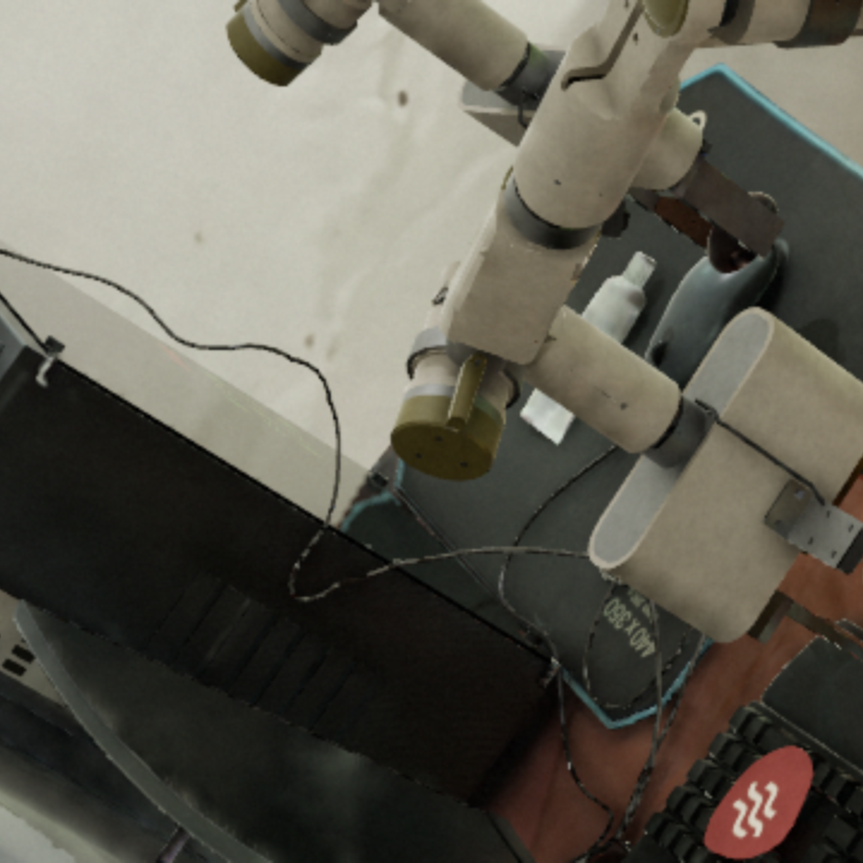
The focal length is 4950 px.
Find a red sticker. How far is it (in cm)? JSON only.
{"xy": [768, 782], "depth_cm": 272.3}
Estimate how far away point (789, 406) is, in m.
2.481
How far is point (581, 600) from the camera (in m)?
3.032
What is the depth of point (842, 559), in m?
2.475
